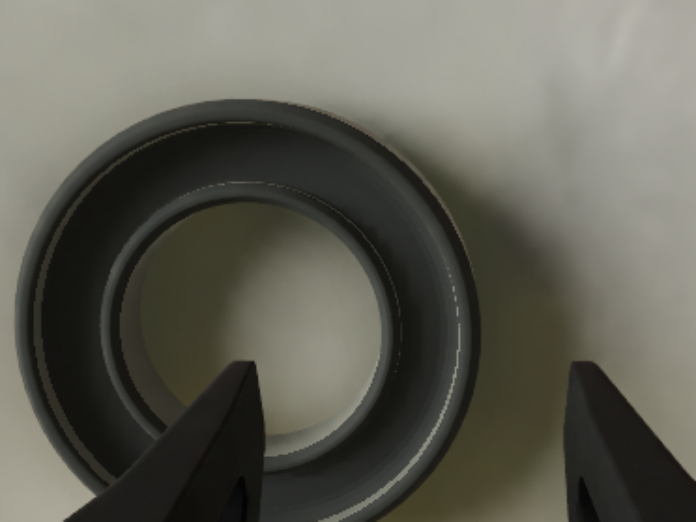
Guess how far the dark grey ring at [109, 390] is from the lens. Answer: Estimated at 181 millimeters.
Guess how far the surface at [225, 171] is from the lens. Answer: Estimated at 174 millimeters.
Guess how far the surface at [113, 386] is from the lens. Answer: Estimated at 181 millimeters.
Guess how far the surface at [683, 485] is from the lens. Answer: Estimated at 101 millimeters.
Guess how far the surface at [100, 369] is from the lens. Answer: Estimated at 180 millimeters.
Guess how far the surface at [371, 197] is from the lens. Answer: Estimated at 173 millimeters.
